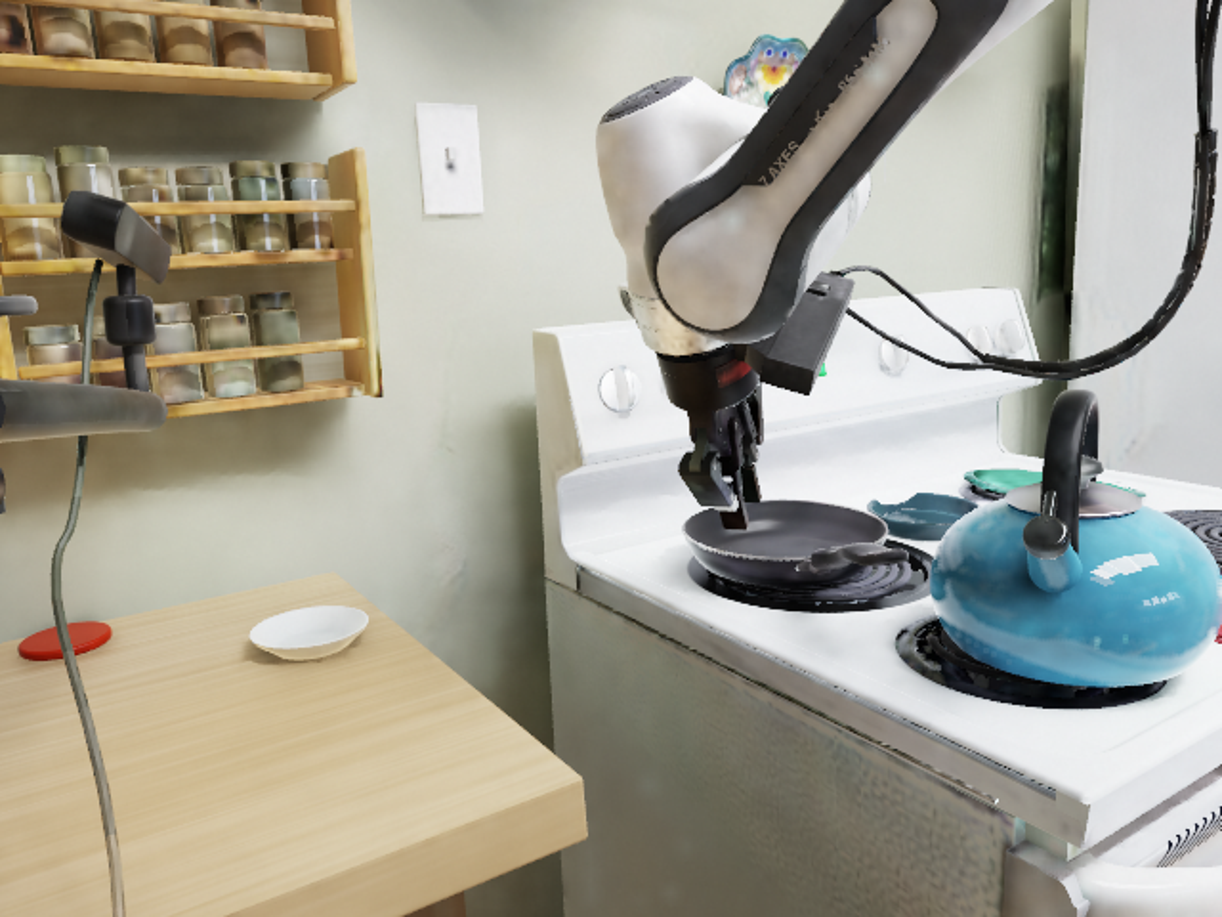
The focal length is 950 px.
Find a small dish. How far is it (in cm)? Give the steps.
Location: (304, 627)
Opposite edges: (252, 640), (366, 626)
Span in the image = sqrt((366 - 252)^2 + (640 - 626)^2) = 115 px
True span: about 9.3 cm
Distance = focal length * true span / span in the image = 950 * 9.3 / 115 = 76.8 cm
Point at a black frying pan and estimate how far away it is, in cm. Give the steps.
Location: (770, 554)
Opposite edges: (687, 542), (884, 542)
Span in the image = 884 - 687 = 197 px
True span: about 18.3 cm
Distance = focal length * true span / span in the image = 950 * 18.3 / 197 = 88.2 cm
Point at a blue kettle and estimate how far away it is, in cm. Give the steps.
Location: (1087, 572)
Opposite edges: (961, 649), (1153, 510)
Span in the image = sqrt((1153 - 961)^2 + (649 - 510)^2) = 237 px
True span: about 16.7 cm
Distance = focal length * true span / span in the image = 950 * 16.7 / 237 = 66.9 cm
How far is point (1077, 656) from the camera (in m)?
0.634
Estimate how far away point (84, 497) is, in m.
0.885
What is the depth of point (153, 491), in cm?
91.6
